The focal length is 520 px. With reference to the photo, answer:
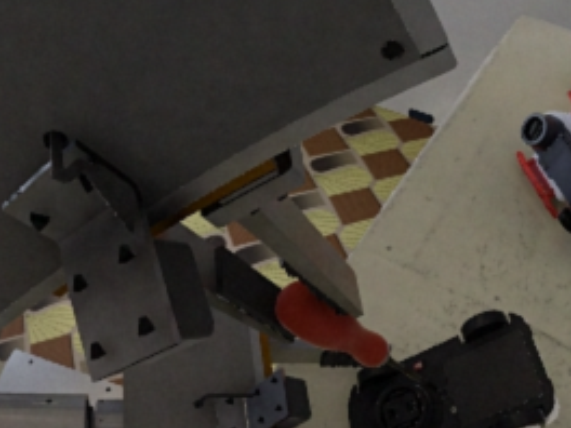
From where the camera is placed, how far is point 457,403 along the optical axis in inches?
11.20

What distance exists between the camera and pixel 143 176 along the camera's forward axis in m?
0.109

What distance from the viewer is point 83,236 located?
0.375 ft

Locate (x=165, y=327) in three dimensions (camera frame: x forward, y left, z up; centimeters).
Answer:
(9.9, 2.4, -2.2)

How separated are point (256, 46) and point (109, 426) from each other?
23.0 centimetres

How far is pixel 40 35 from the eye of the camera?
80mm

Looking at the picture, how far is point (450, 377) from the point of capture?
0.296 meters

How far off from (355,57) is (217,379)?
0.233m

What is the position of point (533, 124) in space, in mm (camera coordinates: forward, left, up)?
(462, -233, 95)

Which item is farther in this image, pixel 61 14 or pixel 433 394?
pixel 433 394

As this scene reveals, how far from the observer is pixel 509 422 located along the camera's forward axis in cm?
24.8

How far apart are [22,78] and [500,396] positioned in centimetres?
28.3

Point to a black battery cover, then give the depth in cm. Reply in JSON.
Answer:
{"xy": [494, 364], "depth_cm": 28.3}

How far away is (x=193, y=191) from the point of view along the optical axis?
11.5 centimetres

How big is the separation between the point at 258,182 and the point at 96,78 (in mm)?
45

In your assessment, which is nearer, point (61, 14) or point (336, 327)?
point (61, 14)

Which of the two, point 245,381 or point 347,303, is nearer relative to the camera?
point 347,303

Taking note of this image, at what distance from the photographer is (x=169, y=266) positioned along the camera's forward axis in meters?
0.110
